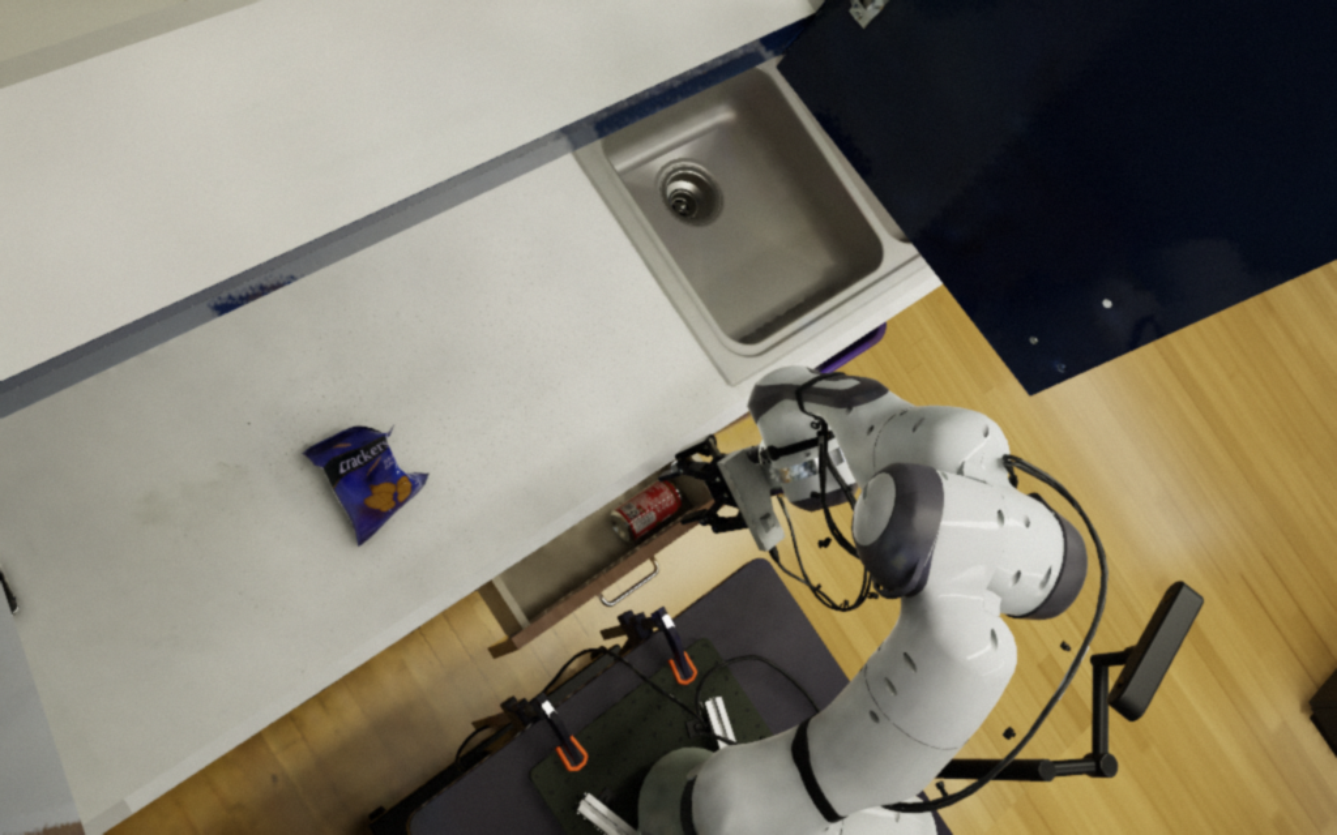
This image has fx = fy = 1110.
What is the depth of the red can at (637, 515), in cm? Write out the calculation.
Actual size ≈ 11.4 cm
Edges: (615, 530), (677, 489)
Apparent size = √((677 − 615)² + (530 − 489)²) = 74 px
Distance from the camera = focal length × actual size / apparent size = 1110 × 11.4 / 74 = 171.0 cm
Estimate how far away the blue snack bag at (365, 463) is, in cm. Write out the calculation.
Actual size ≈ 12.4 cm
Edges: (345, 429), (395, 512)
Apparent size = √((395 − 345)² + (512 − 429)²) = 97 px
Distance from the camera = focal length × actual size / apparent size = 1110 × 12.4 / 97 = 141.9 cm
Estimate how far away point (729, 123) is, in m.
1.958
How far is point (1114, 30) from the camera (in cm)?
84.8
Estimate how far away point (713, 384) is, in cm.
166.3
